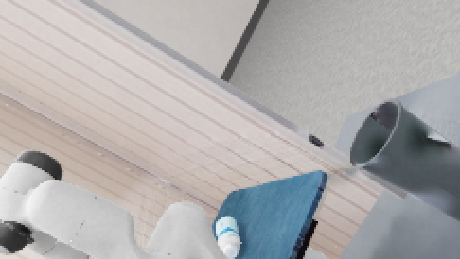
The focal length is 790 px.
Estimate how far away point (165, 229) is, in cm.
159.4
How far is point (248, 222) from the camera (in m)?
2.346
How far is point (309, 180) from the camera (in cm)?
213.0
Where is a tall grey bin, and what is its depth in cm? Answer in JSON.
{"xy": [457, 186], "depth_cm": 239.3}
